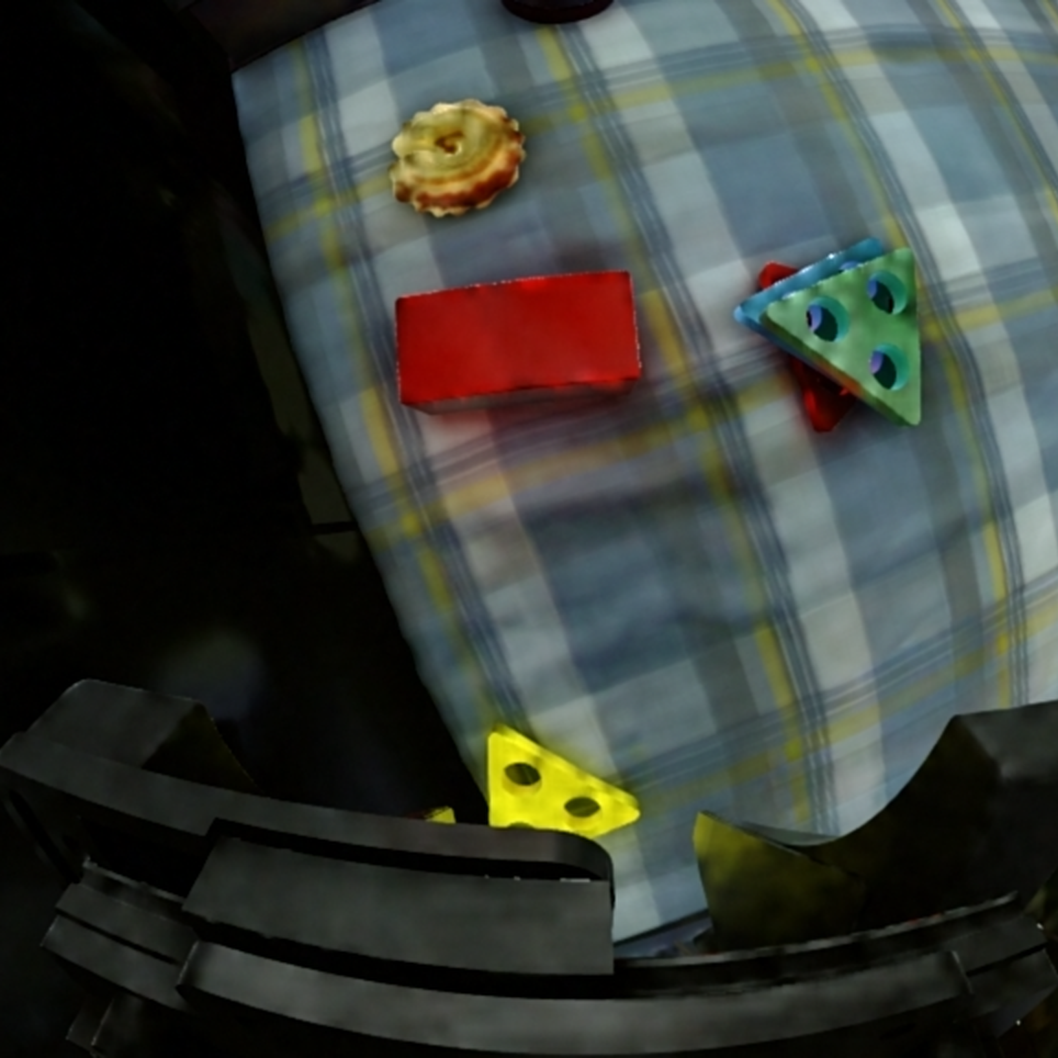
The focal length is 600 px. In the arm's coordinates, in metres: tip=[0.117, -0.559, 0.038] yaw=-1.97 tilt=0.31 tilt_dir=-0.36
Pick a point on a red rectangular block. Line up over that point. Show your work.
Red rectangular block: at (438, 346)
Going straight down, the gripper lands at: (576, 786)
Error right in the picture: about -0.037 m
Error up in the picture: about 0.123 m
Picture right, in the arm's axes = (cos(yaw), sin(yaw)) = (cos(-1.97), sin(-1.97)) = (-0.389, -0.921)
Picture up, in the arm's axes = (-sin(yaw), cos(yaw)) = (0.921, -0.389)
Move = error right * picture right + error up * picture up = -0.037 * (-0.389, -0.921) + 0.123 * (0.921, -0.389) = (0.128, -0.014) m
New position = tip + move = (0.117, -0.559) + (0.128, -0.014) = (0.245, -0.573) m
Distance to move = sqrt(0.128^2 + (-0.014)^2) = 0.129 m
Lined up to begin with (within 0.02 m)? 0.129 >= 0.02, so no
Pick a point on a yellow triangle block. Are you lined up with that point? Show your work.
Yellow triangle block: at (518, 805)
Going straight down, the gripper lands at: (576, 786)
Error right in the picture: about -0.018 m
Error up in the picture: about -0.007 m
Picture right, in the arm's axes = (cos(yaw), sin(yaw)) = (cos(-1.97), sin(-1.97)) = (-0.389, -0.921)
Picture up, in the arm's axes = (-sin(yaw), cos(yaw)) = (0.921, -0.389)
Move = error right * picture right + error up * picture up = -0.018 * (-0.389, -0.921) + (-0.007) * (0.921, -0.389) = (0.001, 0.019) m
New position = tip + move = (0.117, -0.559) + (0.001, 0.019) = (0.118, -0.540) m
Distance to move = sqrt(0.001^2 + 0.019^2) = 0.019 m
Lined up (within 0.02 m)? 0.019 < 0.02, so yes
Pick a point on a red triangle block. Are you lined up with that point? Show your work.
Red triangle block: at (829, 410)
Going straight down, the gripper lands at: (576, 786)
Error right in the picture: about 0.070 m
Error up in the picture: about 0.114 m
Picture right, in the arm's axes = (cos(yaw), sin(yaw)) = (cos(-1.97), sin(-1.97)) = (-0.389, -0.921)
Picture up, in the arm's axes = (-sin(yaw), cos(yaw)) = (0.921, -0.389)
Move = error right * picture right + error up * picture up = 0.070 * (-0.389, -0.921) + 0.114 * (0.921, -0.389) = (0.078, -0.109) m
New position = tip + move = (0.117, -0.559) + (0.078, -0.109) = (0.195, -0.668) m
Distance to move = sqrt(0.078^2 + (-0.109)^2) = 0.134 m
Lined up (within 0.02 m)? 0.134 >= 0.02, so no
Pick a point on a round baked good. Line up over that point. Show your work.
Round baked good: at (480, 146)
Going straight down, the gripper lands at: (576, 786)
Error right in the picture: about -0.035 m
Error up in the picture: about 0.193 m
Picture right, in the arm's axes = (cos(yaw), sin(yaw)) = (cos(-1.97), sin(-1.97)) = (-0.389, -0.921)
Picture up, in the arm's axes = (-sin(yaw), cos(yaw)) = (0.921, -0.389)
Move = error right * picture right + error up * picture up = -0.035 * (-0.389, -0.921) + 0.193 * (0.921, -0.389) = (0.191, -0.043) m
New position = tip + move = (0.117, -0.559) + (0.191, -0.043) = (0.308, -0.602) m
Distance to move = sqrt(0.191^2 + (-0.043)^2) = 0.196 m
Lined up to begin with (within 0.02 m)? 0.196 >= 0.02, so no
